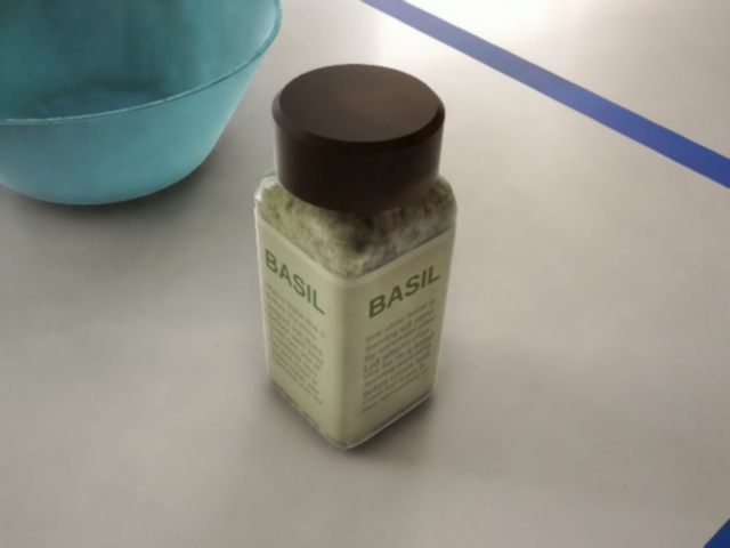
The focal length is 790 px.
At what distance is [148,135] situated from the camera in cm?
29.0

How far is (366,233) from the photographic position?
19.6 cm

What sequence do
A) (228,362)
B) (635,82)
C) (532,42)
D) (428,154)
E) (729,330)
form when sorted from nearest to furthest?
(428,154) → (228,362) → (729,330) → (635,82) → (532,42)

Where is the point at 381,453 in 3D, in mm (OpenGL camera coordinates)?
(5, -57, -248)

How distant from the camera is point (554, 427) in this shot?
0.259 m

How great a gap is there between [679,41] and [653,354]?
279 mm

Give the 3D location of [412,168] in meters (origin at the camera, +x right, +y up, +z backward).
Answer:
(0.011, 0.025, -0.190)

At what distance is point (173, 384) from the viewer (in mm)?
266

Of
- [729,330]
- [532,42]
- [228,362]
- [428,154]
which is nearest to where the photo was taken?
[428,154]

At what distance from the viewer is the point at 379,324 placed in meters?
0.218

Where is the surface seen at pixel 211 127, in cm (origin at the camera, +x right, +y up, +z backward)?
(-6.3, 6.0, -32.1)

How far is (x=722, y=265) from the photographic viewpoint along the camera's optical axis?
12.81 inches

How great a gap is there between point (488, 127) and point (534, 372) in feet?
0.540

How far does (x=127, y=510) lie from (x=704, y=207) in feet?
0.899

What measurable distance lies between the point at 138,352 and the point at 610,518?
0.164 meters

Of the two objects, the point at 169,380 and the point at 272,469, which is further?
the point at 169,380

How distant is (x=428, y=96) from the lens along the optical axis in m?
0.200

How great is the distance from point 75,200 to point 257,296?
9.2cm

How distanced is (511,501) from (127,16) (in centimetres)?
30.6

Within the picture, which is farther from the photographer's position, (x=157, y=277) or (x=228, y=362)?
(x=157, y=277)

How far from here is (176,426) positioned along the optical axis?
0.830ft

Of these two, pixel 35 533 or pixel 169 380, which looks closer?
pixel 35 533

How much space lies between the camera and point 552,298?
0.306 metres
